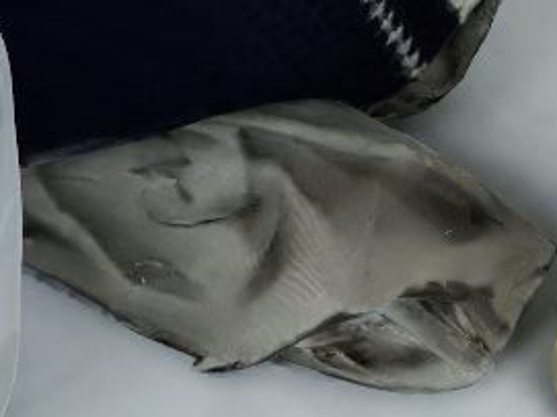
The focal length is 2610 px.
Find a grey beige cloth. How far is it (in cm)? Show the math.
Location: (276, 263)
Opposite edges: (253, 106), (354, 384)
Size in pixels = √((354 - 253)² + (384 - 106)²) = 296 px
Real size ≈ 10.9 cm
Distance from the camera = focal length · real size / size in pixels = 2610 · 10.9 / 296 = 96.1 cm
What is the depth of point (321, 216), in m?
0.94
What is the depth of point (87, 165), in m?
0.95
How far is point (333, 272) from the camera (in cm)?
93.7
